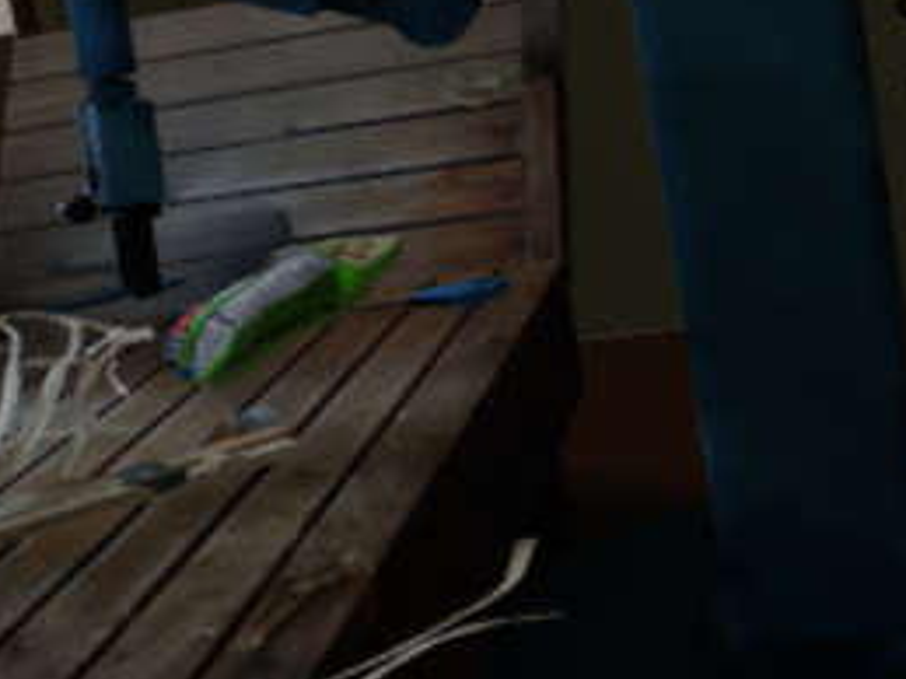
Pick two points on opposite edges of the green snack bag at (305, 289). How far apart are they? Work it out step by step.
Actual size ≈ 19.5 cm
Edge pixels: (172, 371), (397, 234)
Size in pixels = √((397 − 172)² + (371 − 234)²) = 263 px
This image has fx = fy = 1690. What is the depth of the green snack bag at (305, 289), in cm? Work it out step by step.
Distance = focal length × actual size / size in pixels = 1690 × 19.5 / 263 = 125.3 cm
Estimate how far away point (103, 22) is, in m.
1.400
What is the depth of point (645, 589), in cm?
129.3
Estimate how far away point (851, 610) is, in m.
1.110
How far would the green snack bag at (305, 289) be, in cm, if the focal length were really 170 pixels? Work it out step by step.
Distance = focal length × actual size / size in pixels = 170 × 19.5 / 263 = 12.6 cm
